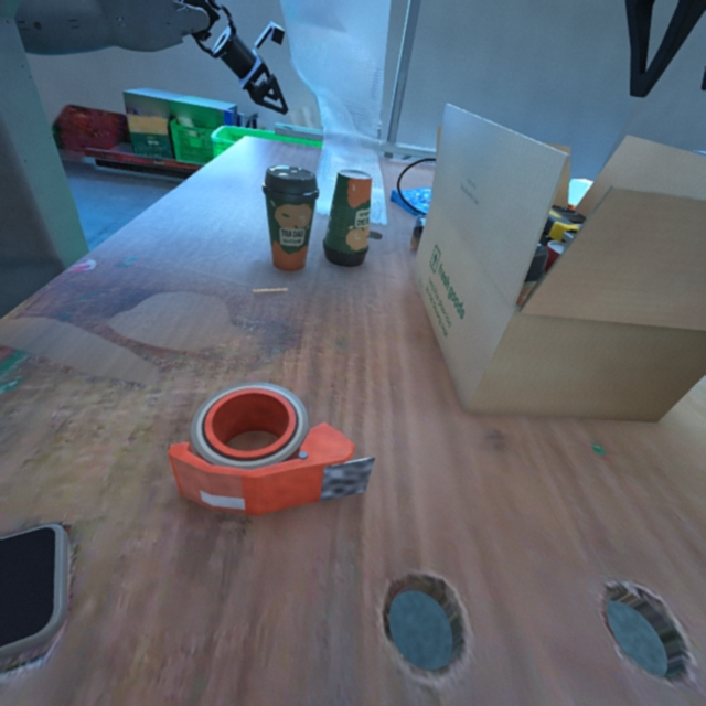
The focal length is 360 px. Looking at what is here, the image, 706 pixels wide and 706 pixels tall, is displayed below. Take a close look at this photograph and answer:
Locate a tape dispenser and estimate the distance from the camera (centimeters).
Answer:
(235, 477), 25.6 centimeters

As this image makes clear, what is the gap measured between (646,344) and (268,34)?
2.938ft

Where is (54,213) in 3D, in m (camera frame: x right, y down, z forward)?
(-0.442, -0.207, 0.540)

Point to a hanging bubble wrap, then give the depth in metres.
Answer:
[331,49], 1.256 metres

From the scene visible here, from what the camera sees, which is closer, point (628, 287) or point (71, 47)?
point (628, 287)

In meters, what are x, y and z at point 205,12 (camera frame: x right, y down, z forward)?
(-0.274, -0.634, 0.679)

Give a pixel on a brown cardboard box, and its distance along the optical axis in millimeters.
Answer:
(649, 331), 348 millimeters

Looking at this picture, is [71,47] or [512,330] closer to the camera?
[512,330]

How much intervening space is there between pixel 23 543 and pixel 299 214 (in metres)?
0.473

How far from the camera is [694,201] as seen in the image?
239 millimetres

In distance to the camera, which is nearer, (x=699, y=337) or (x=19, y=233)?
(x=699, y=337)

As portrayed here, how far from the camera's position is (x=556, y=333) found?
34.4 cm

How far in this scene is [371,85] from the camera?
4.331 ft

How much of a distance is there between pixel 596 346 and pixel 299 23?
1.449m

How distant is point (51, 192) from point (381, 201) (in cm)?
68.7

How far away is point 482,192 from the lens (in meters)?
0.385

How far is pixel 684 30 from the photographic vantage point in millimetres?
257

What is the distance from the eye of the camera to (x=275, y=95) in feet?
2.918

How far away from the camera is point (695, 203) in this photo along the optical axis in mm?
240

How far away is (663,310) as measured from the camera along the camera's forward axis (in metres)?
0.323
